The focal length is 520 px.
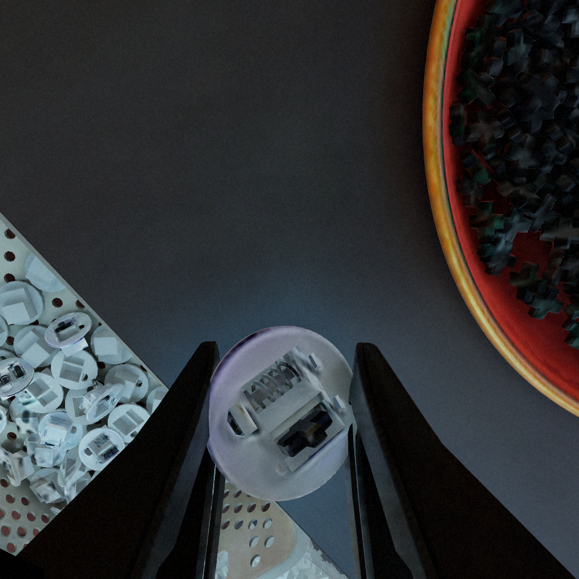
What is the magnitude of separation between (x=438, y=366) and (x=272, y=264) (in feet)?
0.231

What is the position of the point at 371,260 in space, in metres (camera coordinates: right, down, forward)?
(0.027, -0.010, 0.175)

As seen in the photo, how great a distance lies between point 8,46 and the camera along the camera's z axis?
0.150m

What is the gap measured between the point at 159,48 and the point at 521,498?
20.7 centimetres

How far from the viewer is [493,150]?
5.78 inches

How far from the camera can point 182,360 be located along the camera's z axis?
0.181 metres

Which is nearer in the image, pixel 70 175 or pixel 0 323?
pixel 70 175

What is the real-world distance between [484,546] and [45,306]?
0.382m

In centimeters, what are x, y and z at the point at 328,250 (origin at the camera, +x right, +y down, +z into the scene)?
(1.3, -1.3, 17.3)

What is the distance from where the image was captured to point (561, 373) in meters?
0.168

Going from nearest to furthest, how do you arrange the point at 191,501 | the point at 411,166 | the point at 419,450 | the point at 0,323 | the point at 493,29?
the point at 419,450
the point at 191,501
the point at 493,29
the point at 411,166
the point at 0,323

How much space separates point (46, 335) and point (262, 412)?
0.307 meters

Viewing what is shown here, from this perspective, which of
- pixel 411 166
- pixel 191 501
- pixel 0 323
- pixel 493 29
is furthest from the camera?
pixel 0 323

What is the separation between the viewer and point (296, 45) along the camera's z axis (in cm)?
15.5

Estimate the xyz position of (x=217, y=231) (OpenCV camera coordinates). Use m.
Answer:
(-0.023, -0.019, 0.169)

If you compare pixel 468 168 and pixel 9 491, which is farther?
pixel 9 491

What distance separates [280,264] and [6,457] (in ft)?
1.112

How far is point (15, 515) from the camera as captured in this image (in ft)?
1.438

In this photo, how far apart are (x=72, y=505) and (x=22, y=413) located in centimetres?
38.0

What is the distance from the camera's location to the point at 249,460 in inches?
3.82

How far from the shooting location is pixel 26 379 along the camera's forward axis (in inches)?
14.57

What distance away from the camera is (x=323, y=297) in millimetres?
178

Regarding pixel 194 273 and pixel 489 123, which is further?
pixel 194 273
